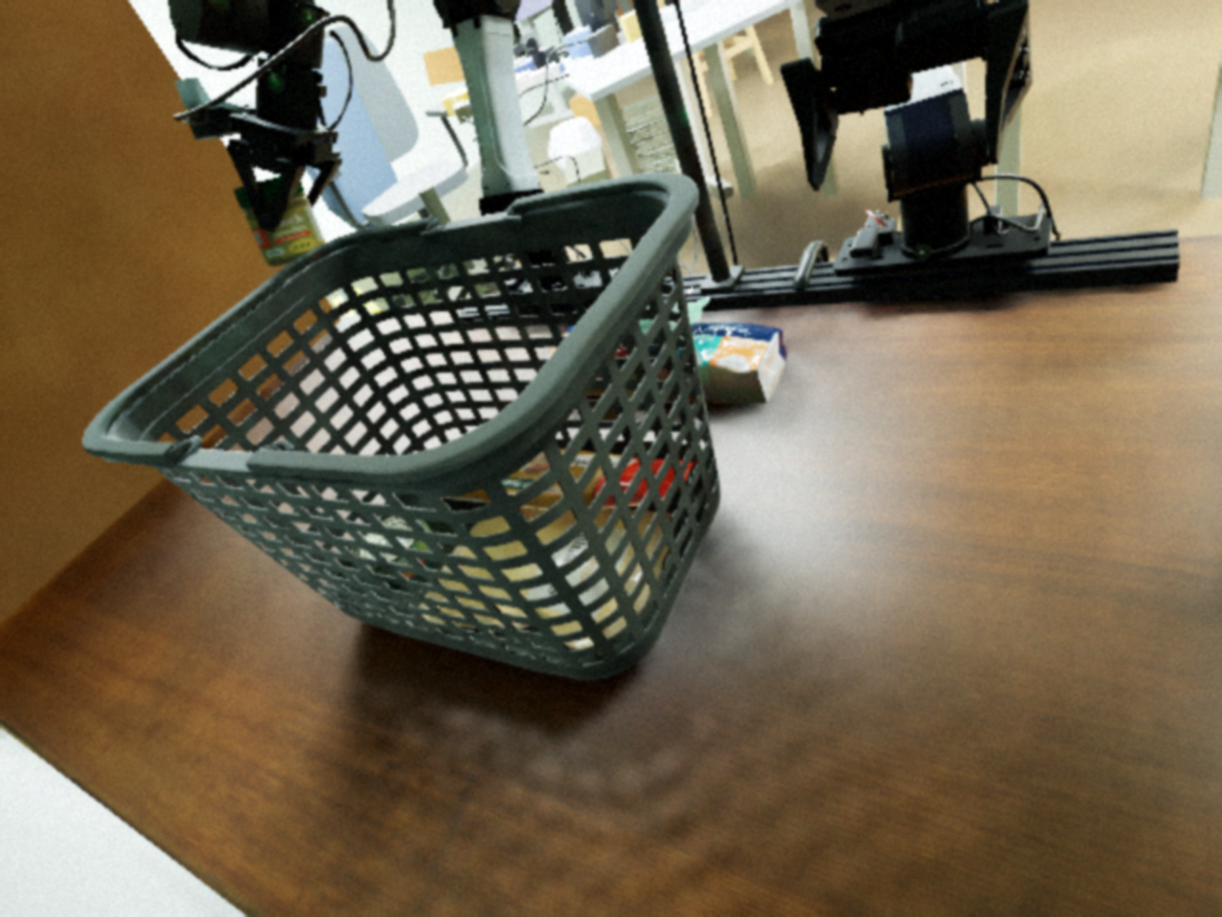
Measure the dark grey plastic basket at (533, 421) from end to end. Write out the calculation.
Physical size ≈ 39.4 cm
Opposite edges: (126, 463), (708, 419)
Size in the image = √((708 - 126)² + (463 - 419)²) = 584 px
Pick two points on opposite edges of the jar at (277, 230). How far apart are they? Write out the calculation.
Physical size ≈ 6.6 cm
Opposite edges: (255, 240), (314, 215)
Size in the image = √((314 - 255)² + (240 - 215)²) = 64 px
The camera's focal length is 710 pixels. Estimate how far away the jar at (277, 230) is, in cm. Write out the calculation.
Depth = focal length · physical size / size in the image = 710 · 6.6 / 64 = 73.2 cm
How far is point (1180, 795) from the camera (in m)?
0.36
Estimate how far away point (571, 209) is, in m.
0.53
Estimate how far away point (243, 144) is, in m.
0.68
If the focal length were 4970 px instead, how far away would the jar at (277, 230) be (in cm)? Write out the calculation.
Depth = focal length · physical size / size in the image = 4970 · 6.6 / 64 = 512.5 cm
